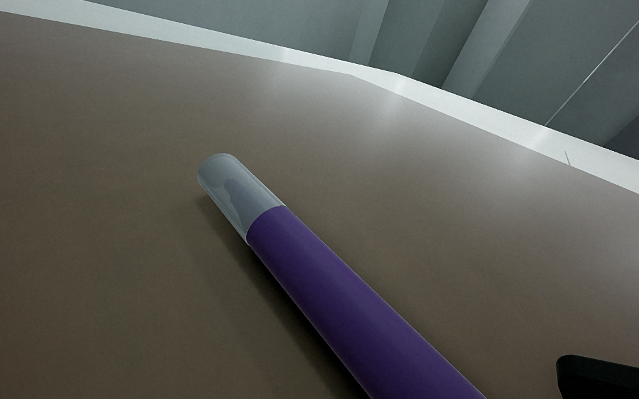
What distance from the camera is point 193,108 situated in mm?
142

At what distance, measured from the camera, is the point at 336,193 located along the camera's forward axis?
105 millimetres

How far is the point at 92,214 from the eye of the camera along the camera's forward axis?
0.212 feet

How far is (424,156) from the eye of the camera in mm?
180

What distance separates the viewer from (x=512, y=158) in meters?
0.255

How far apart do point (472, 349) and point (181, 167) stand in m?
0.122

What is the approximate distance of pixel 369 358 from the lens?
4.0 cm

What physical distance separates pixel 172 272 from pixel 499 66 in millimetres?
1876

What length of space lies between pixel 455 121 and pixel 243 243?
0.427m

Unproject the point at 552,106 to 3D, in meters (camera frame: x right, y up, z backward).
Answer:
(1.314, 0.522, -1.164)

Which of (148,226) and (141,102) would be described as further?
(141,102)

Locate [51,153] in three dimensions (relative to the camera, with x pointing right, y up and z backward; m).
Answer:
(-0.100, 0.017, -0.080)

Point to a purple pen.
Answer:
[348,314]

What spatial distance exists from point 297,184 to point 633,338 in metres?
0.144

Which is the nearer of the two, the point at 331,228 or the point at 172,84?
the point at 331,228

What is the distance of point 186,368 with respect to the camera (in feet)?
0.141

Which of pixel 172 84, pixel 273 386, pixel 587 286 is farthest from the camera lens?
pixel 172 84

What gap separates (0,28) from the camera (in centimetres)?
17.2
